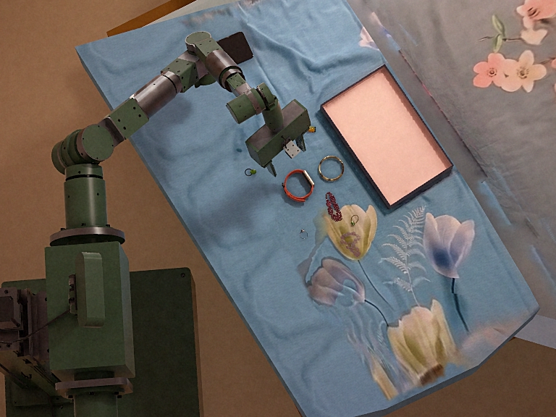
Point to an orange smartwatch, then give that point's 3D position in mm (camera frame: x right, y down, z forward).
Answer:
(308,182), at (74, -64, 4114)

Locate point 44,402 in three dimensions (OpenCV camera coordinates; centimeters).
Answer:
(-61.5, 51.0, 450.3)

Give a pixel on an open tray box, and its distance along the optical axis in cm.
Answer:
[401, 135], 416.1 cm

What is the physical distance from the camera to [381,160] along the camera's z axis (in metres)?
4.147

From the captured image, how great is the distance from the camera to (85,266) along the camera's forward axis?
11.449 ft

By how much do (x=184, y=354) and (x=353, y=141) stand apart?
0.796 metres

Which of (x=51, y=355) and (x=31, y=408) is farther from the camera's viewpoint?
(x=31, y=408)

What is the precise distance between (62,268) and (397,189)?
2.934 ft

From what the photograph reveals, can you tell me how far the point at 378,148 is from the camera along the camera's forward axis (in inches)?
163.55

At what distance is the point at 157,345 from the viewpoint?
178.99 inches

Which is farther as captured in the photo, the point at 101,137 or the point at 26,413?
the point at 26,413

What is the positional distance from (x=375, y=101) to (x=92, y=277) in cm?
101.0

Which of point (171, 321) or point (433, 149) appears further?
point (171, 321)

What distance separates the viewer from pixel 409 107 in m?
4.177

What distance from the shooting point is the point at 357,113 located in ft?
13.702

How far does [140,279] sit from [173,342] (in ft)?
0.640

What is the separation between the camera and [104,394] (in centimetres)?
367.0

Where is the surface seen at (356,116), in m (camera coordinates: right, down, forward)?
(0.192, -0.224, 4.174)

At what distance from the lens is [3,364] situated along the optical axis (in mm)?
4099
